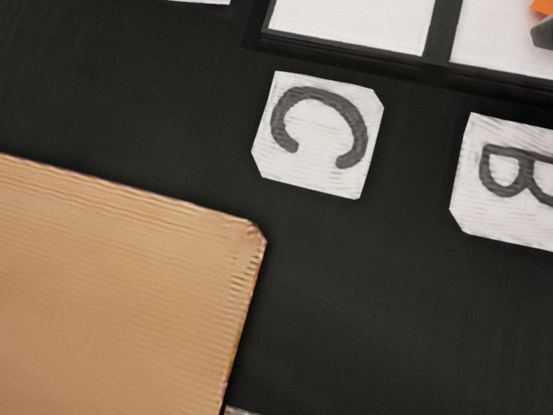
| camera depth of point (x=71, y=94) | 30.7 centimetres. |
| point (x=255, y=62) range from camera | 30.2 centimetres. |
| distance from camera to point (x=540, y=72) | 28.8 centimetres. |
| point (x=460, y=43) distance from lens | 29.5 centimetres. |
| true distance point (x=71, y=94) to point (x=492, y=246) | 23.7 centimetres. |
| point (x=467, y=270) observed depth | 26.7 centimetres. |
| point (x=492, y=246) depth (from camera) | 26.9 centimetres. |
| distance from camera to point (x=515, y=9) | 29.7 centimetres. |
